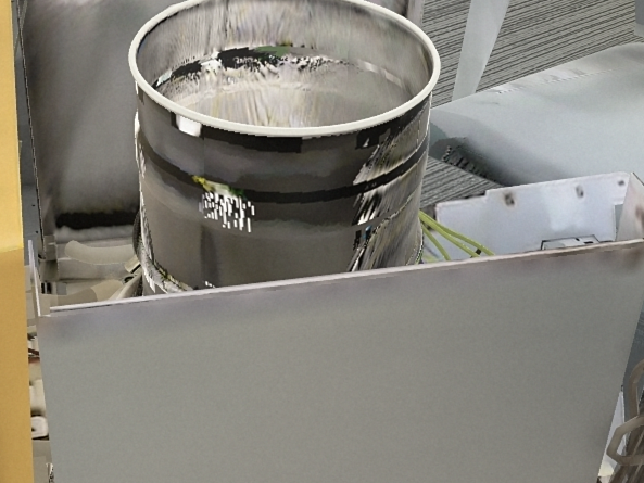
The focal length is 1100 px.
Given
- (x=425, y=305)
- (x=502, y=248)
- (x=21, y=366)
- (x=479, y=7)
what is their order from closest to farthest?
(x=21, y=366)
(x=425, y=305)
(x=502, y=248)
(x=479, y=7)

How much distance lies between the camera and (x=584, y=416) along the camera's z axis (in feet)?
1.630

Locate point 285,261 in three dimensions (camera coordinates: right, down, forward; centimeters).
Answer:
(-1.7, 0.9, 50.9)

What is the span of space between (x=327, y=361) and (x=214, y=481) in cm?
7.3

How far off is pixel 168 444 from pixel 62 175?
31.8 cm

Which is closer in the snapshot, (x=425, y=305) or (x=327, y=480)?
(x=425, y=305)

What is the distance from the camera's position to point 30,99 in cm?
67.8

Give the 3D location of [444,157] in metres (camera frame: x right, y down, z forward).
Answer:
(0.150, -0.102, 1.339)

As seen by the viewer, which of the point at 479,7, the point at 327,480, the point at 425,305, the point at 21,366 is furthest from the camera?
the point at 479,7

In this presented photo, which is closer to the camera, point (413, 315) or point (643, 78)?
point (413, 315)

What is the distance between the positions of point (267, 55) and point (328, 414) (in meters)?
0.237

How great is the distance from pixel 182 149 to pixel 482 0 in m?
1.035

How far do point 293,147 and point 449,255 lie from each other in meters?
0.343

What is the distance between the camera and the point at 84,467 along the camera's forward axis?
1.433 ft

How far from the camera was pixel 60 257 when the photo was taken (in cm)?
74.6

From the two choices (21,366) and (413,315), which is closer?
(21,366)

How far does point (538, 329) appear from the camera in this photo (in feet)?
1.501

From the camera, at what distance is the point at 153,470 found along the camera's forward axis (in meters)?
0.447

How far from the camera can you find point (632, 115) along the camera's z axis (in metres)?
1.384

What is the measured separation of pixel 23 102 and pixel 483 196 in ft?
3.043

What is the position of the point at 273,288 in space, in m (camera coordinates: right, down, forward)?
(-0.018, 0.017, 0.409)

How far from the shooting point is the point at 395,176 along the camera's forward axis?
51.0 cm

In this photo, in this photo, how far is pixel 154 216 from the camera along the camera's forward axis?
1.752 ft
